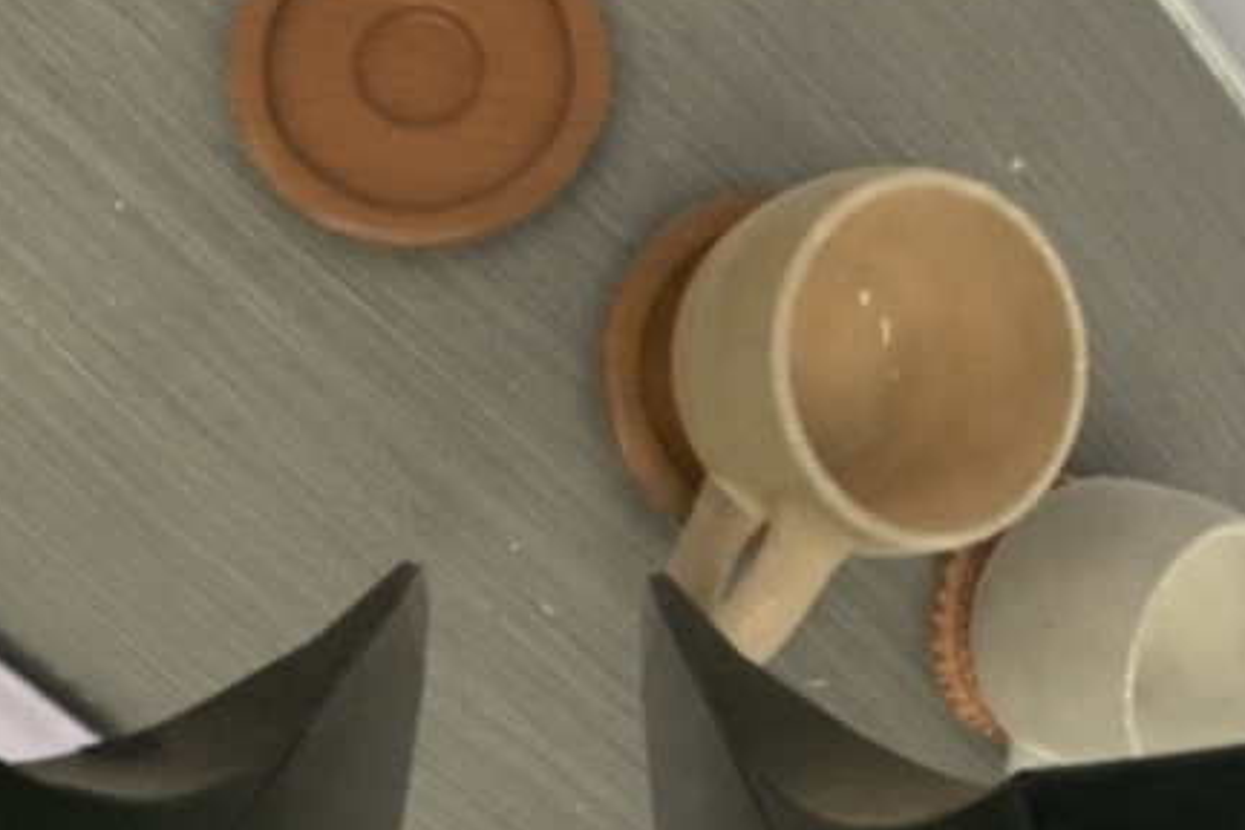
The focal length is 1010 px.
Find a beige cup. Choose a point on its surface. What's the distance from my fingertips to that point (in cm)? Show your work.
Where the fingertips would meet: pixel (526, 552), depth ≈ 14.2 cm
Beige cup: pixel (877, 283), depth ≈ 28.8 cm
Ahead = object depth - fingertip depth = 28.8 - 14.2 = 14.6 cm
Right of the fingertips ≈ 10.5 cm
Down from the fingertips ≈ -6.3 cm
Straight-line distance = sqrt(ahead^2 + right^2 + down^2) = sqrt(14.6^2 + 10.5^2 + (-6.3)^2) = 19.1 cm
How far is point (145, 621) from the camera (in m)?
0.277
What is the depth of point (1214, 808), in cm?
3.0
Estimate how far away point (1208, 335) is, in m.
0.332
